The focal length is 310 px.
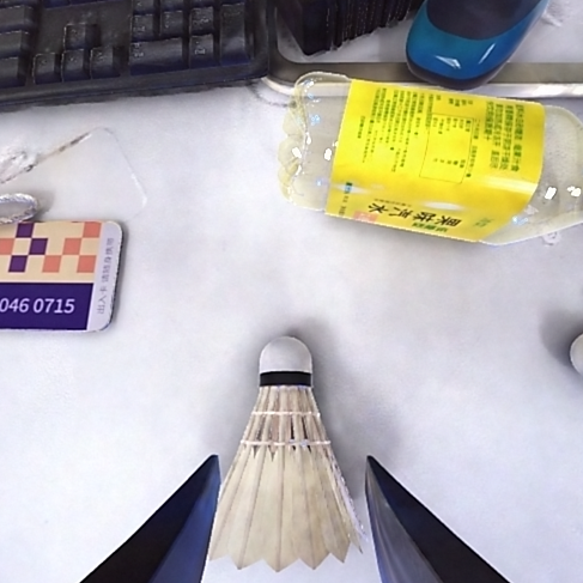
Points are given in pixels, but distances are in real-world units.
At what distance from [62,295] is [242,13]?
19.8 centimetres

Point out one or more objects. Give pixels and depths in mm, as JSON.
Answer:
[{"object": "black keyboard", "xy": [48, 4], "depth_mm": 192}, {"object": "mouse", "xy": [468, 41], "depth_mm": 153}, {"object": "badminton shuttlecock", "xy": [292, 486], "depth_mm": 118}, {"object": "checkered card", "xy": [6, 286], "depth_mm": 183}, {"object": "clear plastic bottle", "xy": [406, 162], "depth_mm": 126}]

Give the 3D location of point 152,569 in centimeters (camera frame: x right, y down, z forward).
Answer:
(-2.4, 4.7, 5.6)

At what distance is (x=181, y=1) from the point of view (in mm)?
181

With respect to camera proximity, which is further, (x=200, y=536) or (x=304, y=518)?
(x=304, y=518)

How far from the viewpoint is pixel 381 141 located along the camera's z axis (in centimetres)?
12.6

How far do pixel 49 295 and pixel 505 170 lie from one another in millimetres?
237

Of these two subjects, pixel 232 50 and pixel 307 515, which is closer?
pixel 307 515

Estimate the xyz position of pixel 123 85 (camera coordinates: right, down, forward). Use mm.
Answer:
(-103, -127, 182)

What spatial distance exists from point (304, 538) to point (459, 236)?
145 mm

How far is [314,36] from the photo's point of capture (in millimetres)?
182

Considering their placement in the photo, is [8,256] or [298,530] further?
[8,256]

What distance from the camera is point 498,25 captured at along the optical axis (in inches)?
5.82

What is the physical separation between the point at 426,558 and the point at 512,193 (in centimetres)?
12.5

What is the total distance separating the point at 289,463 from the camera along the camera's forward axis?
0.406ft

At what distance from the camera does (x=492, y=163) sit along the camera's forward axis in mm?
122

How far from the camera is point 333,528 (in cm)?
11.5

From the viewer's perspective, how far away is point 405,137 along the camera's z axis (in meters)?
0.126
